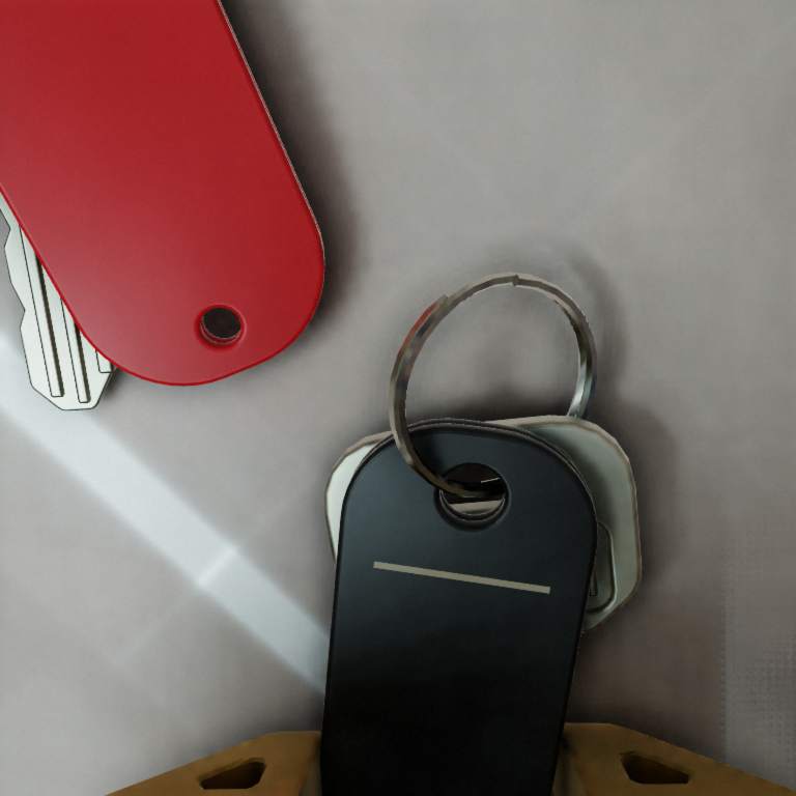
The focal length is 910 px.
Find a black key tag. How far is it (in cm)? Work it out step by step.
Pixel: (541, 567)
Edges: (328, 532), (639, 538)
Size in pixels = sqrt((639 - 328)^2 + (538 - 532)^2) = 311 px
Physical size ≈ 2.7 cm
Depth = focal length * physical size / size in pixels = 910 * 2.7 / 311 = 7.9 cm
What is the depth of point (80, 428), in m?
0.08
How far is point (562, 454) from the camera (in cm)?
7.5
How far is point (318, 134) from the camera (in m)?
0.08
